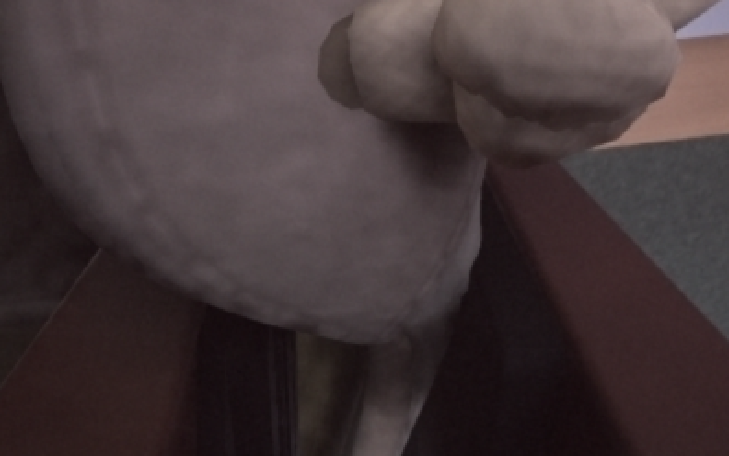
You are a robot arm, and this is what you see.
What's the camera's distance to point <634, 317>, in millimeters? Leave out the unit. 33
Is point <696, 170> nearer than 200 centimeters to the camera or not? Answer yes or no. yes
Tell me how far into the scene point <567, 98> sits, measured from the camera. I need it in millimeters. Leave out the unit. 23
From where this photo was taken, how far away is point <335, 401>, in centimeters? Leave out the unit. 6.4
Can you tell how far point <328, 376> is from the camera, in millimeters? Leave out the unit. 71
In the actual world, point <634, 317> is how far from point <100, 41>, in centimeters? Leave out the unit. 2.6
